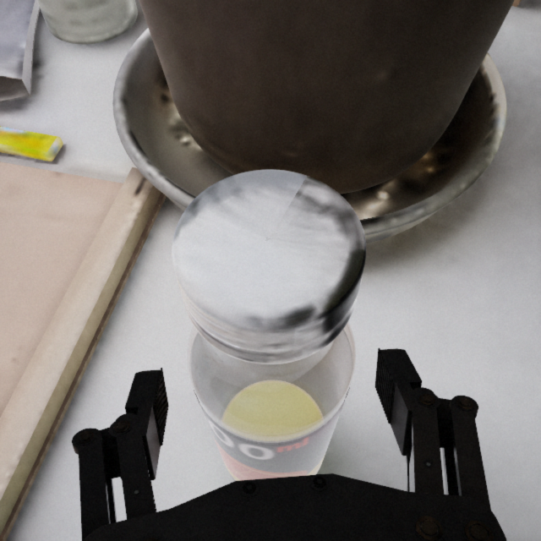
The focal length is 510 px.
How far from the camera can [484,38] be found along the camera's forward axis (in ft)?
0.854

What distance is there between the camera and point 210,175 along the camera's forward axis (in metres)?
0.364

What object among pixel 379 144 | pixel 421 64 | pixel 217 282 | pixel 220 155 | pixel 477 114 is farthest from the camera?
pixel 477 114

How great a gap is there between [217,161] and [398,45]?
0.493 feet

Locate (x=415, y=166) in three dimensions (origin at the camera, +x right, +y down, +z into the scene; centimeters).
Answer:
(10.5, -7.6, 36.7)

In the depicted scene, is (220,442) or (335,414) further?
(220,442)

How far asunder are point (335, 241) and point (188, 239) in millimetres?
31

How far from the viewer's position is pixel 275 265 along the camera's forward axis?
102 millimetres

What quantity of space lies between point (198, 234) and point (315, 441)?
0.090 m

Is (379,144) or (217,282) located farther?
(379,144)

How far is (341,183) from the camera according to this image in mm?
320

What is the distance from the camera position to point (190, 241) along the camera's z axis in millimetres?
106

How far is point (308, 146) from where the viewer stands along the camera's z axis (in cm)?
28.7

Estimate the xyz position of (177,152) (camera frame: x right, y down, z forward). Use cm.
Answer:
(-6.9, -8.7, 37.6)

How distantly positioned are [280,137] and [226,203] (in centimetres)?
18.4

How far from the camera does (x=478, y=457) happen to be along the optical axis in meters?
0.128

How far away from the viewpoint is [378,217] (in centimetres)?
29.7
